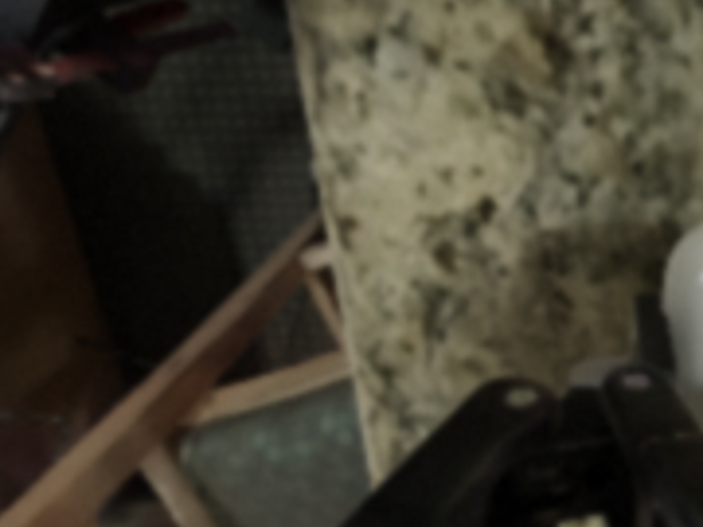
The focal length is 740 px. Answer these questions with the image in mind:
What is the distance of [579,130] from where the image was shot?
168 millimetres

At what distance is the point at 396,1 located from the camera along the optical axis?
0.171 metres

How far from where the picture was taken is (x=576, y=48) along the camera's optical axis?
161 millimetres

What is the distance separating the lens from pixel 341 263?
20.9cm

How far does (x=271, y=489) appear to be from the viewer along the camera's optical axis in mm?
725

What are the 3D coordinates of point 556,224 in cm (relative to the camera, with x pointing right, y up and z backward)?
(5.1, 1.0, -18.0)

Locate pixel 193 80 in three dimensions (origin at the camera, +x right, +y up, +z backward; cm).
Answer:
(-22.1, 29.5, -130.5)

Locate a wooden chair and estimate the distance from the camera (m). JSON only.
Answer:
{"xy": [294, 446], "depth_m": 0.704}

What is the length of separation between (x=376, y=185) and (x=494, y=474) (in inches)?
4.07

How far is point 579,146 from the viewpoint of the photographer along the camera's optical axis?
0.557ft

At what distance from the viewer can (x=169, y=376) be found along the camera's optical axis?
2.744ft

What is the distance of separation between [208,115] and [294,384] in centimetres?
70.3

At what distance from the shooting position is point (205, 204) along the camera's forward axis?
1.399 m
